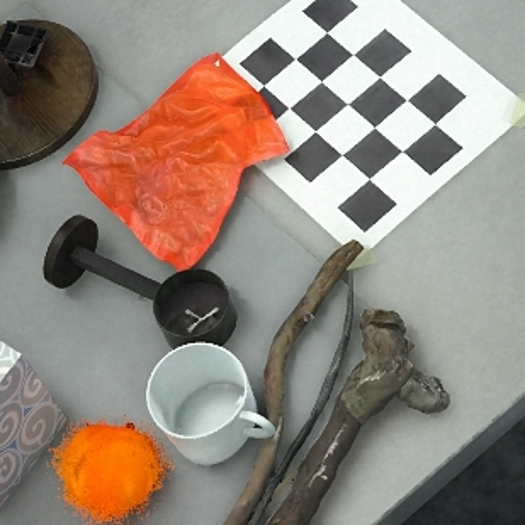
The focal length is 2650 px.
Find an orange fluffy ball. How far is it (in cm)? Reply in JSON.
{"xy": [104, 461], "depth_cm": 227.3}
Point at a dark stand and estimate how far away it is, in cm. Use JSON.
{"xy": [48, 121], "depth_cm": 256.2}
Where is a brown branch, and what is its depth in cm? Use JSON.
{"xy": [247, 502], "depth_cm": 227.3}
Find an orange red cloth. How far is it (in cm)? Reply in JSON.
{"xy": [180, 218], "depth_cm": 245.1}
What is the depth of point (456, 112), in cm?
245.8
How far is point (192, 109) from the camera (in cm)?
252.2
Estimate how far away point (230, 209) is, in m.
2.465
